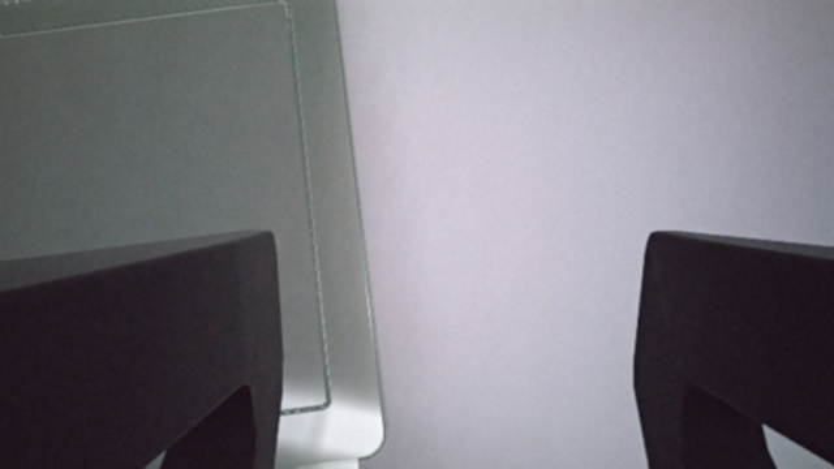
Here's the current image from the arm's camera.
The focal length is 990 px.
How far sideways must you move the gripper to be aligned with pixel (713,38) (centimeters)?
right: 7.6
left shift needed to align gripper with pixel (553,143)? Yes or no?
No
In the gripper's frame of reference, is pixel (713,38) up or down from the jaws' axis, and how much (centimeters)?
down: 2.0
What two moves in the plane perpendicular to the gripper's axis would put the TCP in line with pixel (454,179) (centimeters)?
right: 0.6, then down: 5.3
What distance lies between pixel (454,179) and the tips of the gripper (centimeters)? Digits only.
17.8
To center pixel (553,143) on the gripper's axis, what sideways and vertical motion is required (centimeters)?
right: 3.3, then down: 4.5
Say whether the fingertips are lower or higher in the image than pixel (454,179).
Lower
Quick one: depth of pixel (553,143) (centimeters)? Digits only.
26.1
